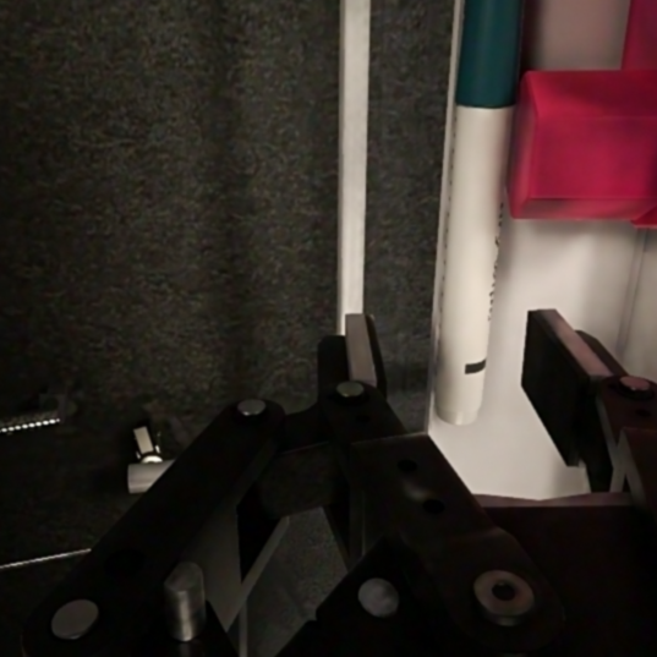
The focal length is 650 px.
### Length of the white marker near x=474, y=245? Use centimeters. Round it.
10 cm.

